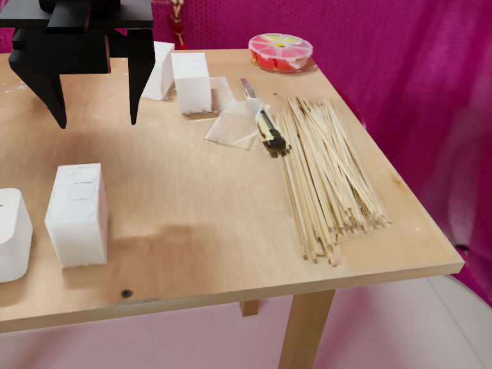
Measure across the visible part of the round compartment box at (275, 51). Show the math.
Physical size ~ 10.3 cm
Edges: (251, 51), (313, 51)
Apparent size = 313 - 251 = 62 px
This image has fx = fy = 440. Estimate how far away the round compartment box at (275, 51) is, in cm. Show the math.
Depth = focal length * physical size / apparent size = 440 * 10.3 / 62 = 73.1 cm
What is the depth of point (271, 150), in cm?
53.0
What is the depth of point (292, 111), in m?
0.60
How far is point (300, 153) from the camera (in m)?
0.53
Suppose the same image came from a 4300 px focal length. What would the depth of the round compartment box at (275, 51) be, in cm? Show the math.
Depth = focal length * physical size / apparent size = 4300 * 10.3 / 62 = 714.4 cm
